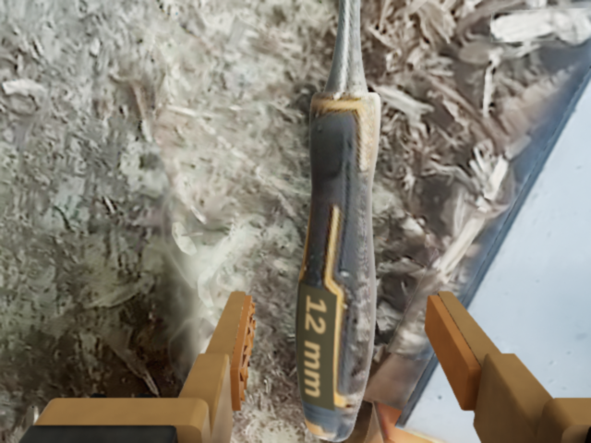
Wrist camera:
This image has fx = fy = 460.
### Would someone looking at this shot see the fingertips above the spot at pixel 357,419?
yep

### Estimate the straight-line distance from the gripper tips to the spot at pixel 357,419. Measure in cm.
10.1 centimeters

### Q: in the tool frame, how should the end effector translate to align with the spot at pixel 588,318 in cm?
right by 10.0 centimeters, down by 2.3 centimeters

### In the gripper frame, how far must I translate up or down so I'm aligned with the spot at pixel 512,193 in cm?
up by 2.5 centimeters

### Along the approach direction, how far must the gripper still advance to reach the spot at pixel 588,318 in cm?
3.2 centimeters

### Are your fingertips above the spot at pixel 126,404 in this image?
yep

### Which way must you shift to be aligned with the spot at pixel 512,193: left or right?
right

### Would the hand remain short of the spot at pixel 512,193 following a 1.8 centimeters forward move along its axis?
yep

